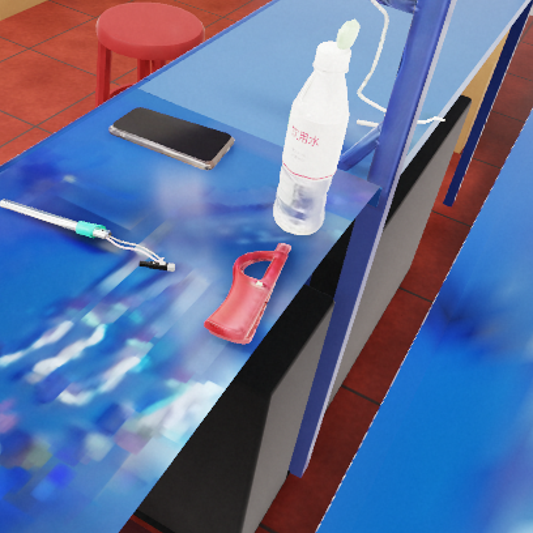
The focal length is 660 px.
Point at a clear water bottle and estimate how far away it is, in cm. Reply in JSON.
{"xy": [308, 114], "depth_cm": 65.8}
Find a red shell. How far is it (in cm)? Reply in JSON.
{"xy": [234, 319], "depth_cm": 62.7}
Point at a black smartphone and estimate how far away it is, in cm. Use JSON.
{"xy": [210, 145], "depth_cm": 85.5}
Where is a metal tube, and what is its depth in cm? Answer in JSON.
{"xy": [88, 230], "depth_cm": 70.9}
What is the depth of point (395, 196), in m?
1.184
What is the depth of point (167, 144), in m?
0.845
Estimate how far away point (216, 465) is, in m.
1.006
